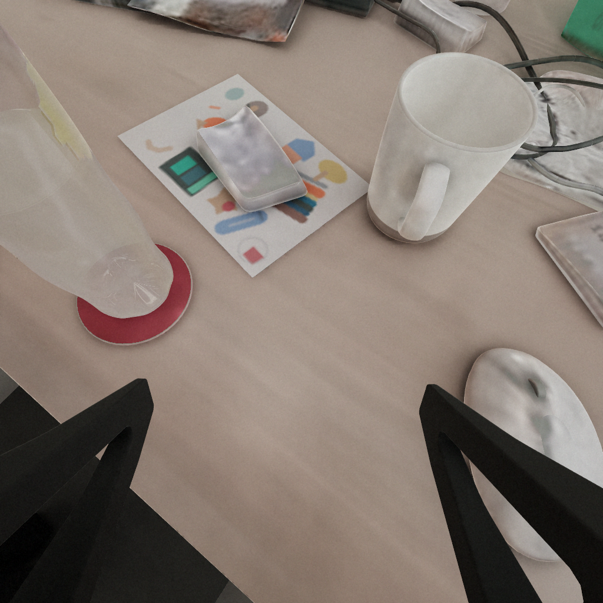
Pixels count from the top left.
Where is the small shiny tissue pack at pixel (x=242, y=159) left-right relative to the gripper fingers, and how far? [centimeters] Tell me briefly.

Probably 4.6 cm left.

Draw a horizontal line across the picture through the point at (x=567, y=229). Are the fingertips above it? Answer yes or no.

No.

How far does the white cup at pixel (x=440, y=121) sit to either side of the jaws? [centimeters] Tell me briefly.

Approximately 11.9 cm right.

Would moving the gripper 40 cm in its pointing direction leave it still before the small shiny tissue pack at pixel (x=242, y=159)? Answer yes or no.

no

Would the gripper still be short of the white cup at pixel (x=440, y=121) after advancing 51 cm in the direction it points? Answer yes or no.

no

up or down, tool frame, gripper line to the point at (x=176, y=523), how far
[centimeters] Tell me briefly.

The point at (x=176, y=523) is 14.1 cm down.

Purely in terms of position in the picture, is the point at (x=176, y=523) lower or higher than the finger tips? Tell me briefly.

The point at (x=176, y=523) is lower in the picture.

